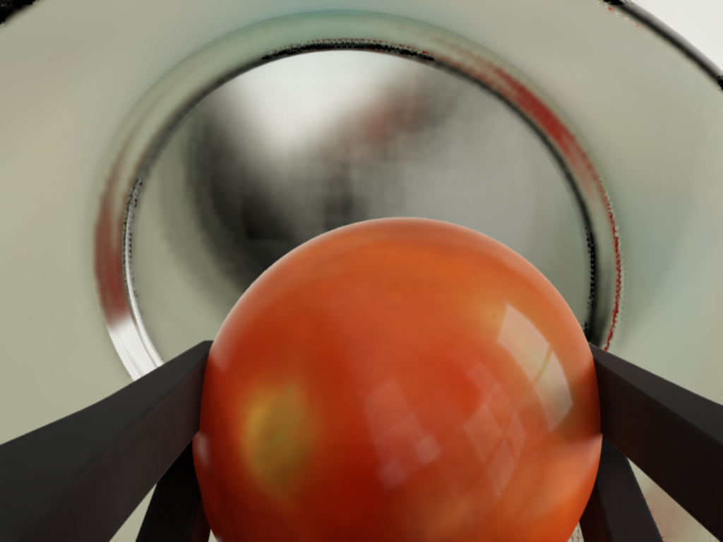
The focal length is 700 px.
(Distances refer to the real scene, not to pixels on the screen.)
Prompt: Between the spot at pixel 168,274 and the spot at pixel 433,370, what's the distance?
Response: approx. 28.3 cm

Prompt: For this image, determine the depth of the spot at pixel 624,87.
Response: approx. 21.1 cm

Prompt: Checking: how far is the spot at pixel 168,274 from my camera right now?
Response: approx. 34.5 cm

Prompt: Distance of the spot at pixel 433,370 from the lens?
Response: approx. 8.2 cm

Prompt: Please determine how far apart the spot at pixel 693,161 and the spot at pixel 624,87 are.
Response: approx. 3.1 cm

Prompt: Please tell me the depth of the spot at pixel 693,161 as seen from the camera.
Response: approx. 21.4 cm

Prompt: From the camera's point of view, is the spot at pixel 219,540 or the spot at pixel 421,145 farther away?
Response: the spot at pixel 421,145

